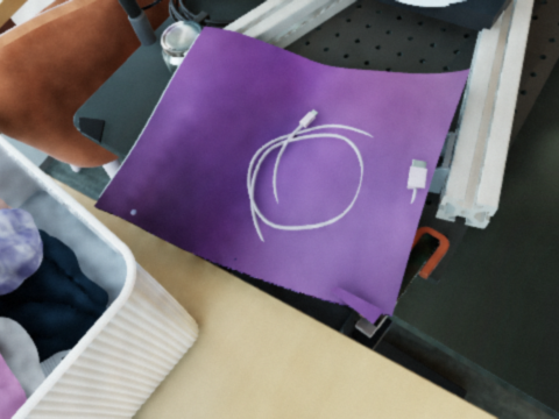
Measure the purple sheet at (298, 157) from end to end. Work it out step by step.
Actual size ≈ 27.0 cm
Edge pixels: (152, 111), (426, 198)
Apparent size = √((426 - 152)² + (198 - 111)²) = 287 px
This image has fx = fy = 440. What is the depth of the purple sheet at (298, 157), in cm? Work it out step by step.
Depth = focal length · actual size / apparent size = 440 · 27.0 / 287 = 41.4 cm
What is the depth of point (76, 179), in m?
1.513
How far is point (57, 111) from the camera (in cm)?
76.8
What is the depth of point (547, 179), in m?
0.397
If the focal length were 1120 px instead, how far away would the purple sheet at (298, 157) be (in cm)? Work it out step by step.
Depth = focal length · actual size / apparent size = 1120 · 27.0 / 287 = 105.4 cm
